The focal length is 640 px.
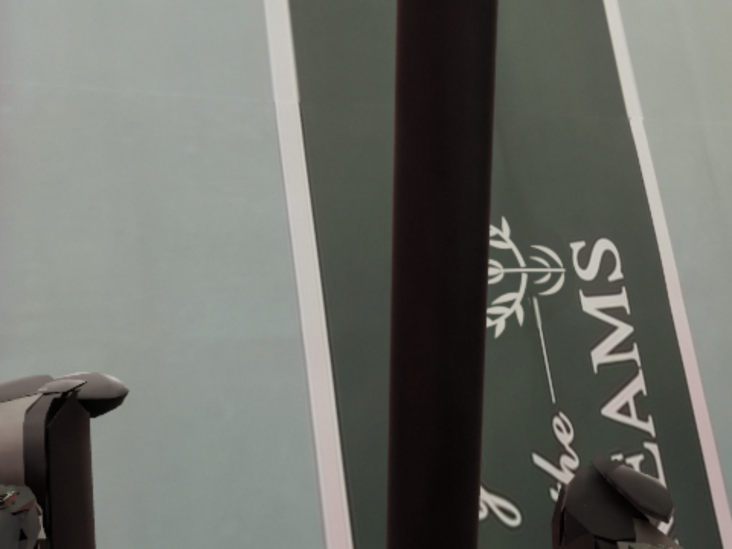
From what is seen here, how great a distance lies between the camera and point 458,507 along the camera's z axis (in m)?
0.145

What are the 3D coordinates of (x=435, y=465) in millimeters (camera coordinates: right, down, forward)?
(15, 42, 143)

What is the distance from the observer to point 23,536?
0.064 meters

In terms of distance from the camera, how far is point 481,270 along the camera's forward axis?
0.465 ft

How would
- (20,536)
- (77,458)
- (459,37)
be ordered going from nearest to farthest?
(20,536) → (77,458) → (459,37)

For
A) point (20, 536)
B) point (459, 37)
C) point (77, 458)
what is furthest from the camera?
point (459, 37)

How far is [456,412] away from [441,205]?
0.045 m

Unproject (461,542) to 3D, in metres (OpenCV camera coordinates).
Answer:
(0.021, 0.060, 0.147)

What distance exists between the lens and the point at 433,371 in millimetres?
141

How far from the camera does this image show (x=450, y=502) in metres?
0.144

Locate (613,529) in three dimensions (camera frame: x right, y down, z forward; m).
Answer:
(0.037, 0.038, 0.099)

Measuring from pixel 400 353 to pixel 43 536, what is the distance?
0.087m

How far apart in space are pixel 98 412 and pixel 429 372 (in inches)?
2.75

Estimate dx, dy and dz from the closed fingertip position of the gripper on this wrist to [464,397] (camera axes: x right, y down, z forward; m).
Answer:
(0.028, -0.017, 0.015)

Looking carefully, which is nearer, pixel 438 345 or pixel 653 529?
pixel 653 529

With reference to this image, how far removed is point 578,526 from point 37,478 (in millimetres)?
79

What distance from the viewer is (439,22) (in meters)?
0.133

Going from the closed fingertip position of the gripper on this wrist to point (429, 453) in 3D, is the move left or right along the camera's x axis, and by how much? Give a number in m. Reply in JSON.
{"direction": "right", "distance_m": 0.021}

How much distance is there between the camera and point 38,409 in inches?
3.34

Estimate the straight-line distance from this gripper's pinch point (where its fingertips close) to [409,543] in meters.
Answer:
0.031

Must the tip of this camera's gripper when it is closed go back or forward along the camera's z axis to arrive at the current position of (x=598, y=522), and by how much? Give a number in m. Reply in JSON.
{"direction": "back", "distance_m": 0.026}

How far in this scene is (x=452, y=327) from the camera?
0.140 meters

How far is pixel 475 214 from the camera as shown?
139 mm

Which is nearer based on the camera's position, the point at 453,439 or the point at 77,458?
the point at 77,458

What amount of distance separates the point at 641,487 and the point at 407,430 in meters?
0.053
